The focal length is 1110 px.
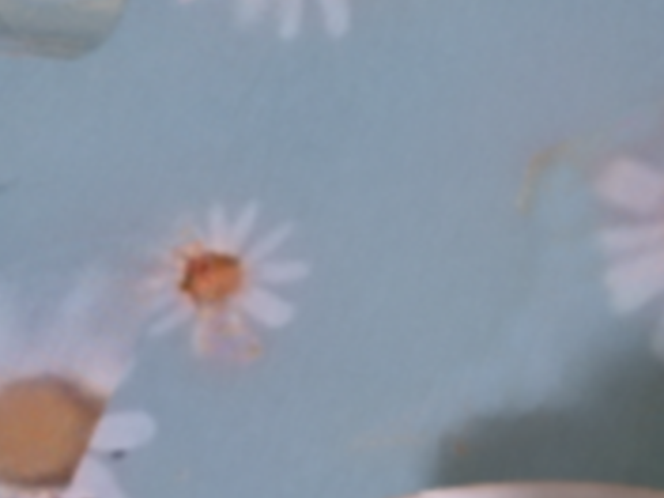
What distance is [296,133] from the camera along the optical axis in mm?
272

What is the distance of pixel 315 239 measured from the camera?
0.857ft

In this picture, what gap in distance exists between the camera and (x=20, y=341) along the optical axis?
0.873 ft

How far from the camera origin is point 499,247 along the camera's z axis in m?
0.252

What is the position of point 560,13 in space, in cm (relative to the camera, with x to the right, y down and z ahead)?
(5.6, -5.7, 27.1)

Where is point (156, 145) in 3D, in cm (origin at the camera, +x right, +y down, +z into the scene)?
(-4.0, -2.4, 27.8)

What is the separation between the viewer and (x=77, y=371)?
0.855 feet

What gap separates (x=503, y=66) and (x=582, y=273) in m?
0.056

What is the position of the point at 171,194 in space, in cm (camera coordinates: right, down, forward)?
(-3.6, -1.2, 27.2)

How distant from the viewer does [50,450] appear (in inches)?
10.03

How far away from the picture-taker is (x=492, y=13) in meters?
0.275

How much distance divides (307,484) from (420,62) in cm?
10.5

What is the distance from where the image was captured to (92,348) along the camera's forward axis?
10.31 inches

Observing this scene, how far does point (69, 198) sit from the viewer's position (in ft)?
0.909
